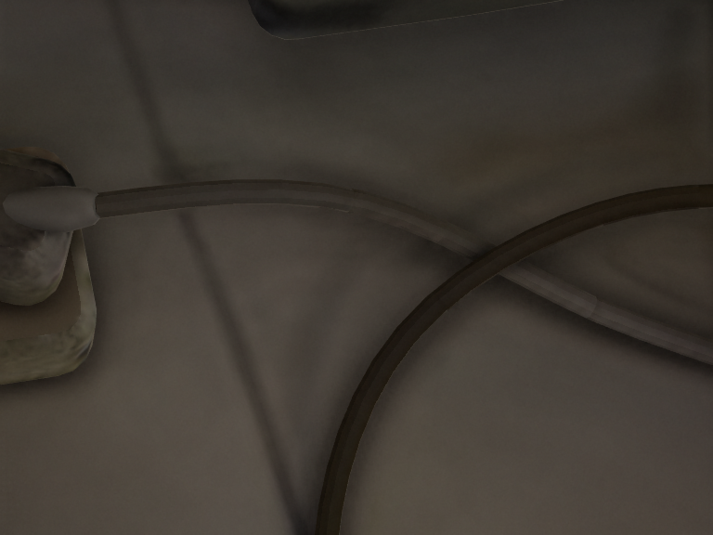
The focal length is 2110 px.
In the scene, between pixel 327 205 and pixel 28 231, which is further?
pixel 327 205

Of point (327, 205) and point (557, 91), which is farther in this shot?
point (557, 91)

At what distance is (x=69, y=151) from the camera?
1.603ft

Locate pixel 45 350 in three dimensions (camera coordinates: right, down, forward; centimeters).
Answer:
(-6.6, 1.8, 44.8)

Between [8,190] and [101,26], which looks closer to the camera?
[8,190]

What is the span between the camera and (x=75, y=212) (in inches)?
16.92

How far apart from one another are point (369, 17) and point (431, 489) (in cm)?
10.6

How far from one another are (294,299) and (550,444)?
0.221 feet

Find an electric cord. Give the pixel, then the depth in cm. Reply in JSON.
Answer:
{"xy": [339, 194], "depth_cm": 46.3}

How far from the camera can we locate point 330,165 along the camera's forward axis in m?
0.499

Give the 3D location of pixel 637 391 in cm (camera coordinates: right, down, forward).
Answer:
(6.5, 2.9, 49.1)

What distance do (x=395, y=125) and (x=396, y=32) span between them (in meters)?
0.025

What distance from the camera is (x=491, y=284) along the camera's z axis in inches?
19.48

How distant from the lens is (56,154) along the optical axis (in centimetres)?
48.8

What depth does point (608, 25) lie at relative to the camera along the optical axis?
0.526 m

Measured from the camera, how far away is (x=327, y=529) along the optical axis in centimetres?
45.5

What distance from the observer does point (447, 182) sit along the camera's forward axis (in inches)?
19.79

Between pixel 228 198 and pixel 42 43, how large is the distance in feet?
0.254
